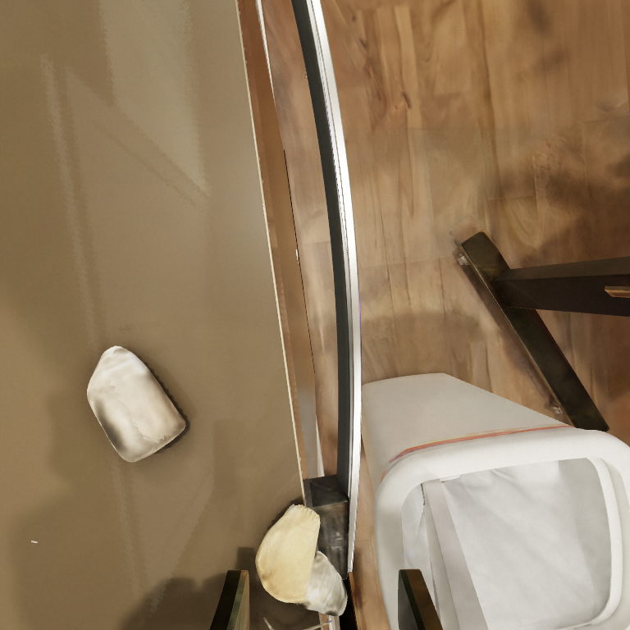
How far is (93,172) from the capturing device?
131 mm

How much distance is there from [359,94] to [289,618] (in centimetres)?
116.0

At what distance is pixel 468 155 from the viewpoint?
1.034 m

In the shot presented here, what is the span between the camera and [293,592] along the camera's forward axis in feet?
0.403

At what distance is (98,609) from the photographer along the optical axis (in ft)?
0.457

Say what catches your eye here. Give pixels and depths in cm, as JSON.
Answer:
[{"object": "white garlic", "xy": [120, 386], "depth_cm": 11.9}, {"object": "white trash can", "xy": [385, 402], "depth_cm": 82.3}]

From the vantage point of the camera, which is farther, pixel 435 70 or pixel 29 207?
pixel 435 70

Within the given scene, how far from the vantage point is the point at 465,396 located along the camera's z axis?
0.771 meters

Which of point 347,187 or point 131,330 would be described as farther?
point 347,187

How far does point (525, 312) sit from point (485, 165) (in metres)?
0.439

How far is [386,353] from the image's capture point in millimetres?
1060

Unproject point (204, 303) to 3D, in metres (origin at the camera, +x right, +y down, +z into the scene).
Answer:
(-0.041, -0.004, 0.134)

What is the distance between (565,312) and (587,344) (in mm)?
119

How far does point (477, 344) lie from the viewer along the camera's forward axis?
3.491 ft

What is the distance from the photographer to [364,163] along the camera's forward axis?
1030 mm

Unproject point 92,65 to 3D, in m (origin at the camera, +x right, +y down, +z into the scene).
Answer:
(-0.080, -0.089, 0.129)

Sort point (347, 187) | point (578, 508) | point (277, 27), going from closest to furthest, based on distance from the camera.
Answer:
1. point (347, 187)
2. point (578, 508)
3. point (277, 27)

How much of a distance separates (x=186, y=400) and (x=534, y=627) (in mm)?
705
